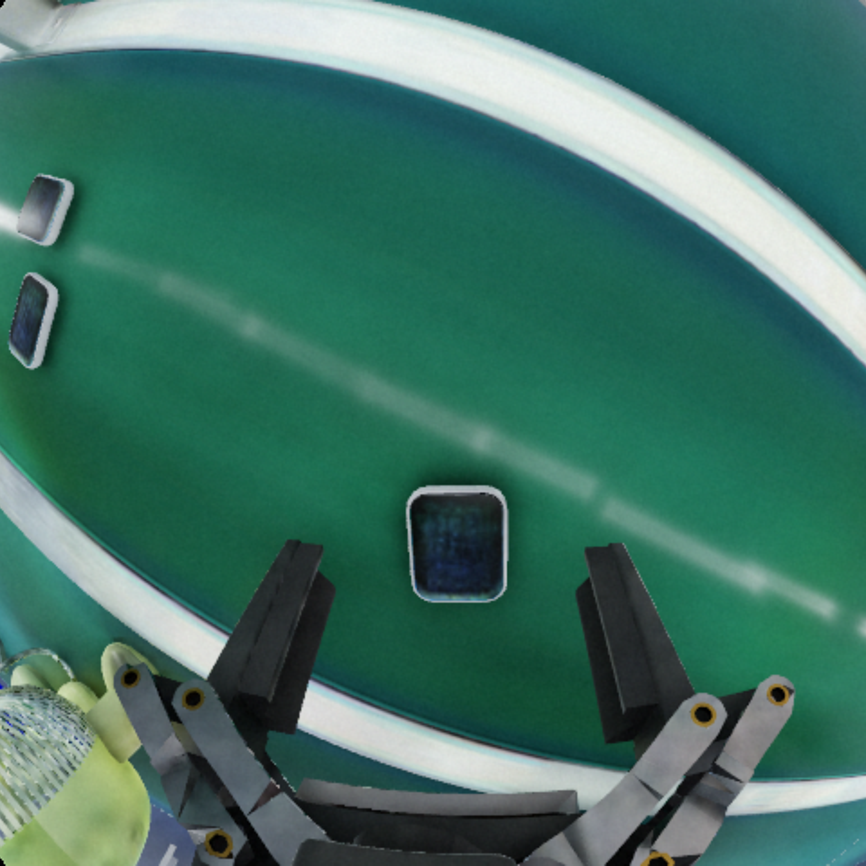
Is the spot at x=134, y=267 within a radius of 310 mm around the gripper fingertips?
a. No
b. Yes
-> b. Yes
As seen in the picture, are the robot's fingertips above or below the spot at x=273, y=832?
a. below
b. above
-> b. above
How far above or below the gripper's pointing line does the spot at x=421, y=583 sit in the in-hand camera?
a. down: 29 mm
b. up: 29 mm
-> a. down: 29 mm
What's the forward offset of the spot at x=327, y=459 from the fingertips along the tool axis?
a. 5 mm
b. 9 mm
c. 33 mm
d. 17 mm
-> c. 33 mm
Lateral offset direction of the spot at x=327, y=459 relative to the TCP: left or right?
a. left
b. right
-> a. left
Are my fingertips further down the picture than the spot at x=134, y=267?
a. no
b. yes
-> b. yes
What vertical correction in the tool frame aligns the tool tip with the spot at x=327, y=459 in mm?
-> Up: 12 mm
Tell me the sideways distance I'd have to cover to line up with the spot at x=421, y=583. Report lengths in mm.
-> Left: 14 mm
